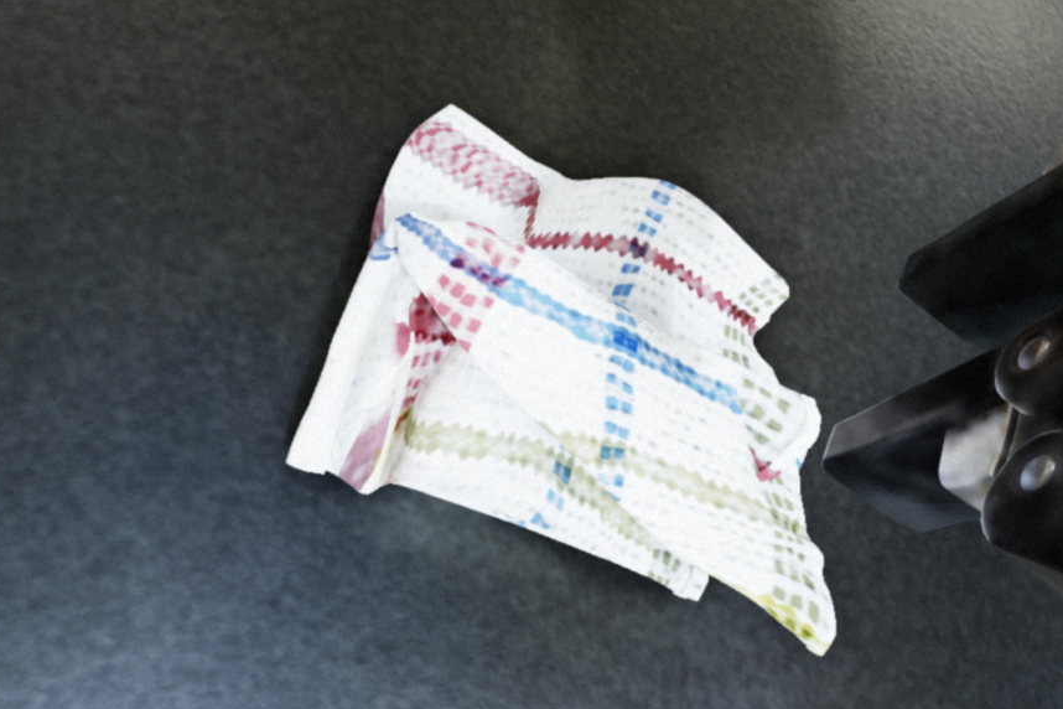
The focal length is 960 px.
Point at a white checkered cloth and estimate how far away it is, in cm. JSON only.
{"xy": [483, 252], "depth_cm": 21.1}
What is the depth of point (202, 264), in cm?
24.5
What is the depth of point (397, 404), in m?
0.228
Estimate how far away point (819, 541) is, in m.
0.291
